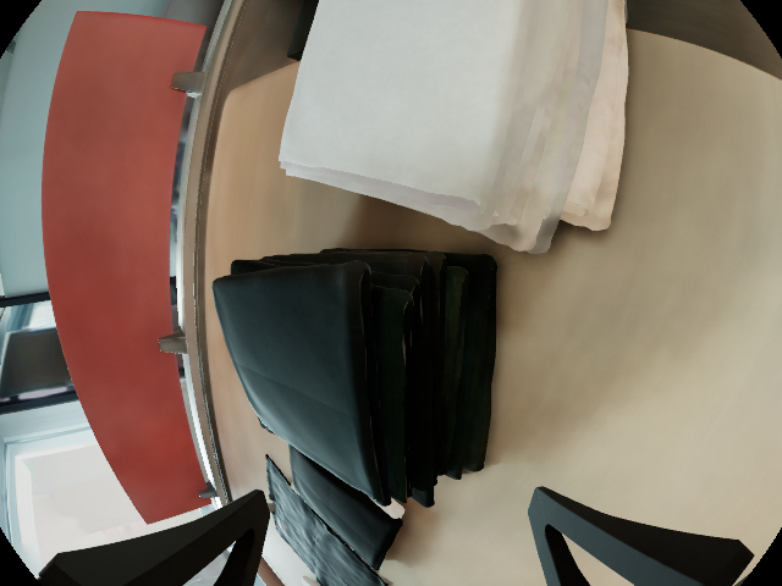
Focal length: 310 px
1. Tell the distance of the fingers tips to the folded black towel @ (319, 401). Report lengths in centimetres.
9.2 centimeters.
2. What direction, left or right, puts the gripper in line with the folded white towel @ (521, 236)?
Right.
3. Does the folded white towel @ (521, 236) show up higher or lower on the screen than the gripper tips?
Higher.
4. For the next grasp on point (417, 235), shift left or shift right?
Right.
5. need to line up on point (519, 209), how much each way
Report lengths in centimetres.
Right 5.7 centimeters / up 10.7 centimeters.
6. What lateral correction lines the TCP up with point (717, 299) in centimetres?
Right 16.0 centimeters.
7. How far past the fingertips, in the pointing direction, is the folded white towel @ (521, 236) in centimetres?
6.9 centimeters.
